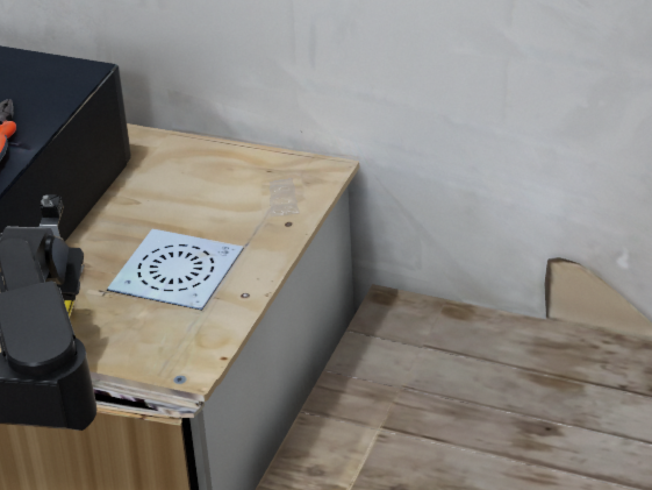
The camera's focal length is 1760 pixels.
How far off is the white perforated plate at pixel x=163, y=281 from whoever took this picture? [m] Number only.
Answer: 2.58
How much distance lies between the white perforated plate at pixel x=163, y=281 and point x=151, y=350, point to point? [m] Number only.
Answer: 0.16
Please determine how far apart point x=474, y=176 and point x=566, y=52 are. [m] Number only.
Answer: 0.28
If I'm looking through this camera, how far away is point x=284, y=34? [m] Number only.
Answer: 2.72
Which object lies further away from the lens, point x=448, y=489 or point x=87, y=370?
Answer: point x=448, y=489
